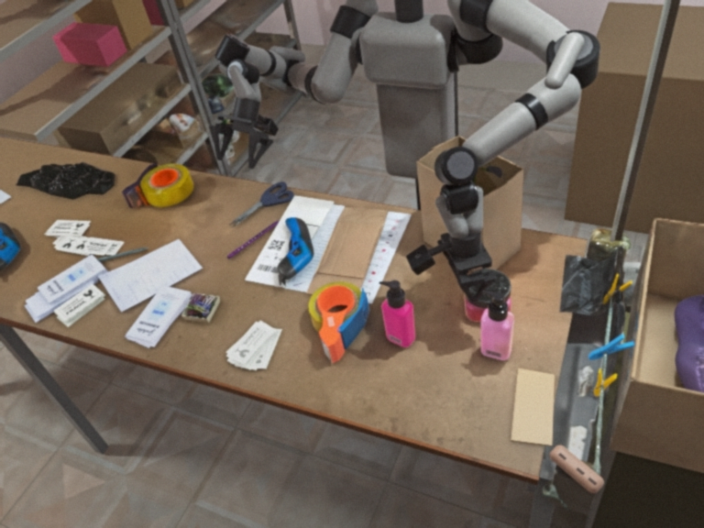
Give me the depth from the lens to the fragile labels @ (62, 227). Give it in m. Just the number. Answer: 1.67
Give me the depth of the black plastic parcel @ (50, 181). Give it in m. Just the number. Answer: 1.82
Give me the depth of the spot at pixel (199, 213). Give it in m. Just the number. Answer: 1.65
